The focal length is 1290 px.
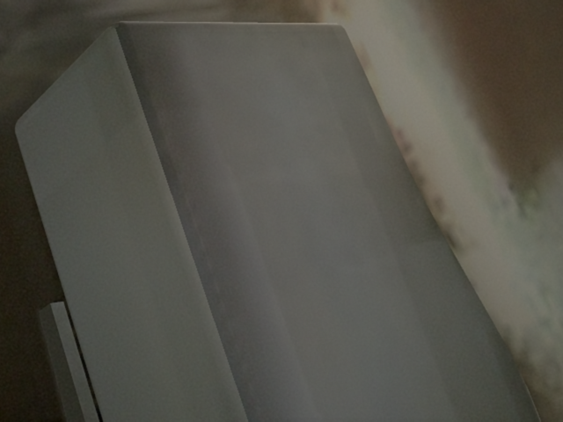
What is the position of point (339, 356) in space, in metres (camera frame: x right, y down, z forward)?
(0.010, 0.026, 0.229)

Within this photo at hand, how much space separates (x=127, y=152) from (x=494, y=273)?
0.076 metres

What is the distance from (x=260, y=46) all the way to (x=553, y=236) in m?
0.066

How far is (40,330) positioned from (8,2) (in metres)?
0.068

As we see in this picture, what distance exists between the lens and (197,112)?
0.232 metres

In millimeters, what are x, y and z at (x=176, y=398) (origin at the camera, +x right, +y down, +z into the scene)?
(-18, 33, 225)

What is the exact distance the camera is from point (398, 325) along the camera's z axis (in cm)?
24.1

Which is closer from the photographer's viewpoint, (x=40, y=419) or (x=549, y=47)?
(x=549, y=47)

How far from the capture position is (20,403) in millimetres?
248

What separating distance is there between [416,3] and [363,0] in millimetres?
15

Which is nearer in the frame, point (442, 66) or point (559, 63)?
point (559, 63)

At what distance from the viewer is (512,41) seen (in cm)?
23.0

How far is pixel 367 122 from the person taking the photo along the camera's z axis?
25.9 cm

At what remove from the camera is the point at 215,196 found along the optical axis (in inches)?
8.92

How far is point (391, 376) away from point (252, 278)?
0.106 ft

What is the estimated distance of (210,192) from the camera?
0.743 ft

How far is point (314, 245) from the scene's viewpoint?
236 millimetres

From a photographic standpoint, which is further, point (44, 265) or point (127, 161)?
point (44, 265)

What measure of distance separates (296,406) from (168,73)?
6.4 centimetres

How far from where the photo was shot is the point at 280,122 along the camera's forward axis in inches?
9.60

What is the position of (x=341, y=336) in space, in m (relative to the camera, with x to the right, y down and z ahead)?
(0.011, 0.022, 0.231)
